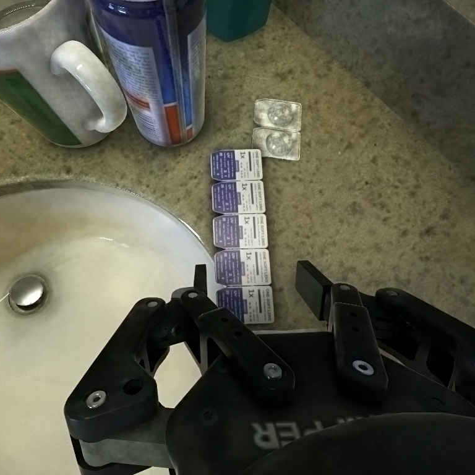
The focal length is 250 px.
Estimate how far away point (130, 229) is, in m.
0.315
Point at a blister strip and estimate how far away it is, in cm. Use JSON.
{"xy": [239, 193], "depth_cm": 21.0}
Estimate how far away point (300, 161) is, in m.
0.227
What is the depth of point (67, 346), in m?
0.325
